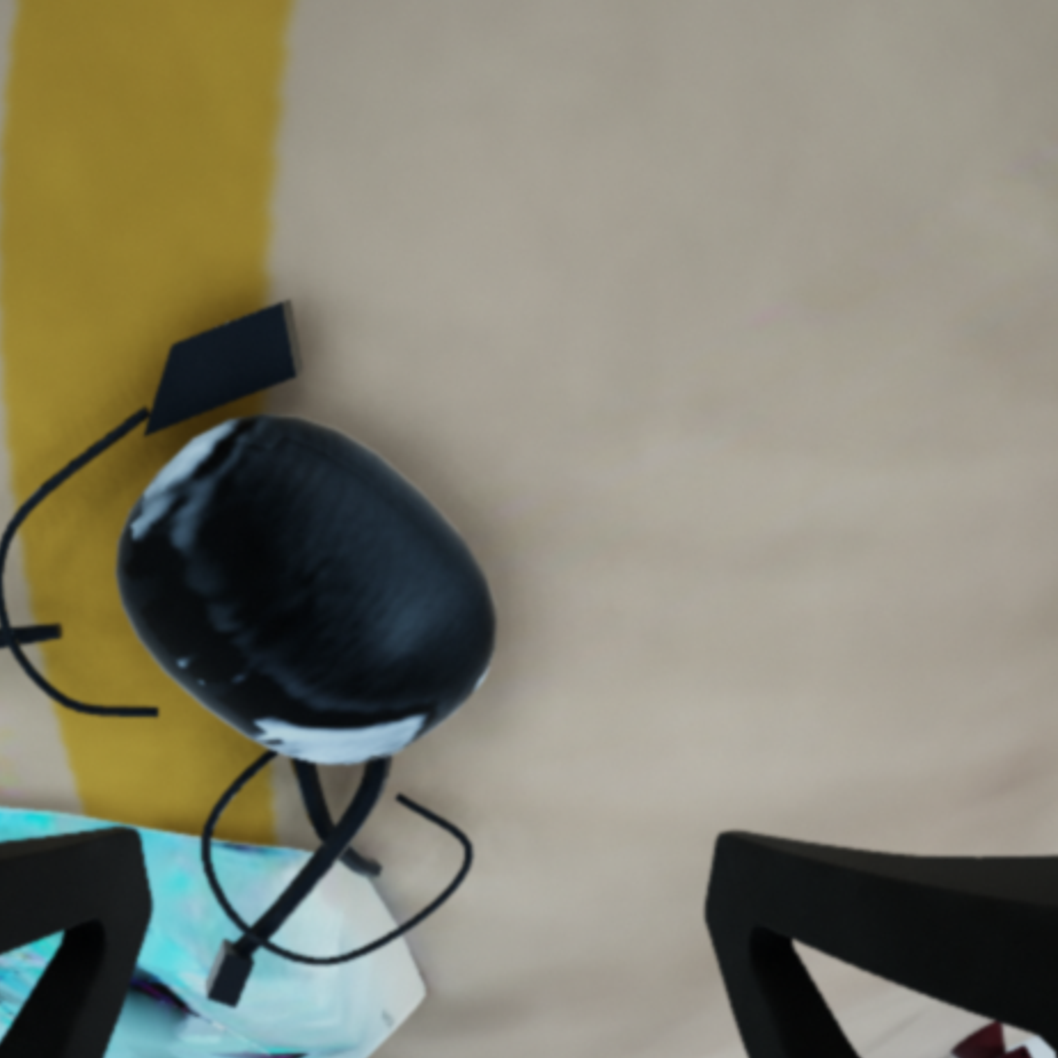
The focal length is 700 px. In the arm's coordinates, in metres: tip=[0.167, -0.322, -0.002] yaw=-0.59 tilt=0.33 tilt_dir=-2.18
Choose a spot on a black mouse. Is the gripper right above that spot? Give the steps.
Black mouse: at (340, 656)
Where the gripper would land: (430, 708)
Offset right in the picture ~ -0.015 m
Offset up in the picture ~ 0.013 m
Picture right, in the arm's axes = (cos(yaw), sin(yaw)) = (cos(-0.59), sin(-0.59)) = (0.831, -0.556)
Picture up, in the arm's axes = (-sin(yaw), cos(yaw)) = (0.556, 0.831)
Move = offset right * picture right + offset up * picture up = -0.015 * (0.831, -0.556) + 0.013 * (0.556, 0.831) = (-0.005, 0.019) m
Goal = tip + move = (0.167, -0.322) + (-0.005, 0.019) = (0.162, -0.303) m
Length of the move = sqrt((-0.005)**2 + 0.019**2) = 0.01965 m
Lined up (within 0.02 m)? 0.01965 < 0.02, so yes
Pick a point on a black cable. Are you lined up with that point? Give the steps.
Black cable: at (317, 811)
Where the gripper would land: (430, 708)
Offset right in the picture ~ -0.024 m
Offset up in the picture ~ -0.039 m
Picture right, in the arm's axes = (cos(yaw), sin(yaw)) = (cos(-0.59), sin(-0.59)) = (0.831, -0.556)
Picture up, in the arm's axes = (-sin(yaw), cos(yaw)) = (0.556, 0.831)
Move = offset right * picture right + offset up * picture up = -0.024 * (0.831, -0.556) + (-0.039) * (0.556, 0.831) = (-0.042, -0.019) m
Goal = tip + move = (0.167, -0.322) + (-0.042, -0.019) = (0.125, -0.341) m
Length of the move = sqrt((-0.042)**2 + (-0.019)**2) = 0.046 m
Lined up (within 0.02 m)? 0.046 >= 0.02, so no
